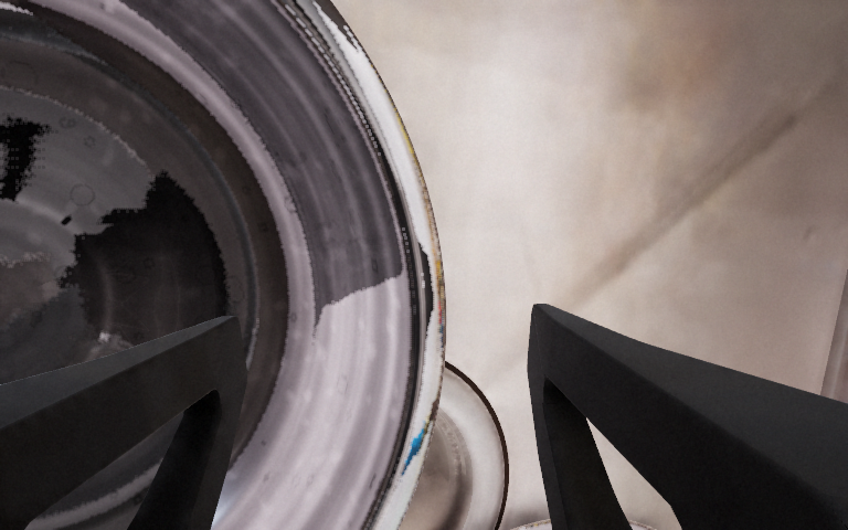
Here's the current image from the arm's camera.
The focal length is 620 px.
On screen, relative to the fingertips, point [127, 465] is lower.
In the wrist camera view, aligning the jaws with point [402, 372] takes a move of 0.2cm right and 2.0cm down.
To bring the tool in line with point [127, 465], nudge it left.
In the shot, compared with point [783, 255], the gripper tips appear lower.
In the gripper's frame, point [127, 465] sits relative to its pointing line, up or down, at 6.6cm down.
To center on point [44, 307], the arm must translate left.
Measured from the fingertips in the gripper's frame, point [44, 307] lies 9.2cm left, 1.9cm down and 4.5cm forward.
